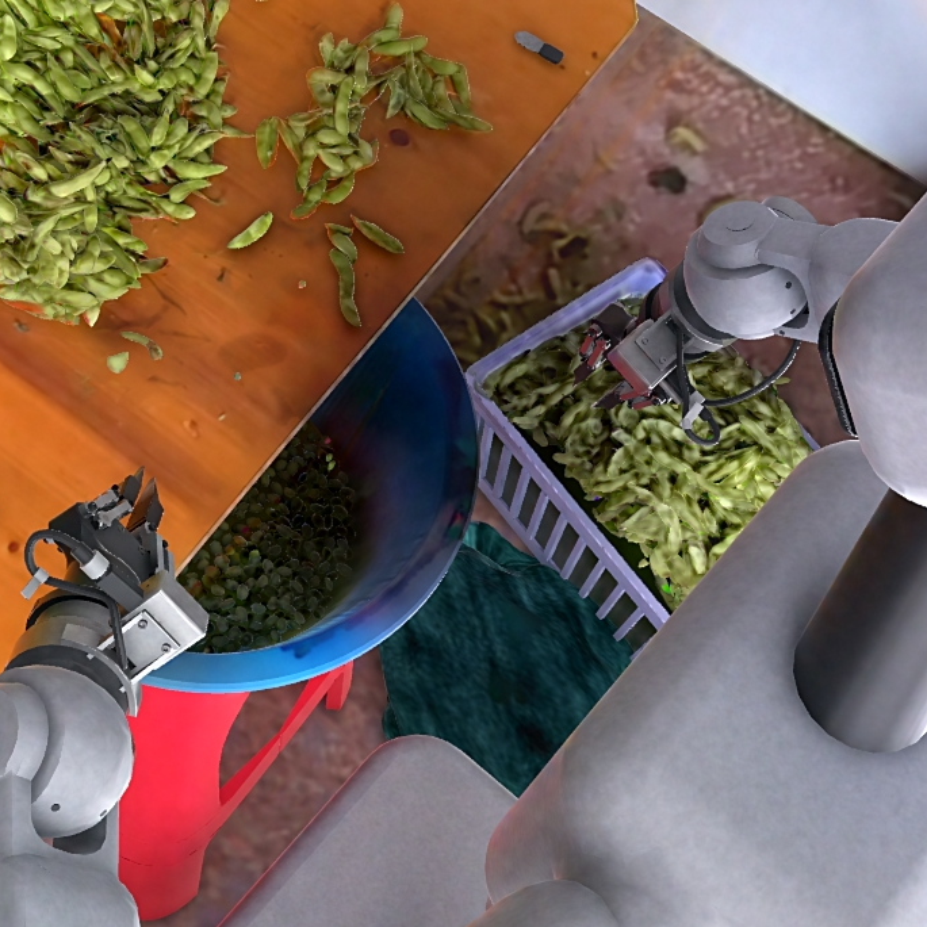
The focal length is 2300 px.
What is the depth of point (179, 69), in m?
1.700
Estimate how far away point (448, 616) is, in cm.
235.5
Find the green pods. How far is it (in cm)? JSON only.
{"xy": [330, 183], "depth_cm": 169.3}
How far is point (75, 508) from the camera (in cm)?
141.2
